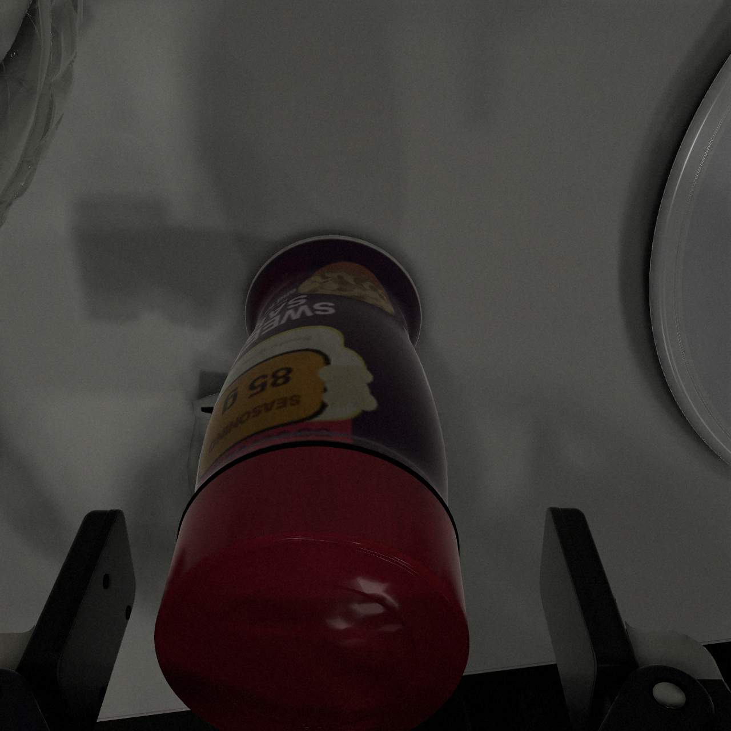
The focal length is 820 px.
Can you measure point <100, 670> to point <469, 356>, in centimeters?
13.8 cm

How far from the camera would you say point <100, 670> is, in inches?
5.4 in

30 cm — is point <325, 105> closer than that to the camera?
yep

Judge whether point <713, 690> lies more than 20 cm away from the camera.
nope

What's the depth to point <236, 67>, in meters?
0.200 m

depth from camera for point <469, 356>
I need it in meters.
0.241 m

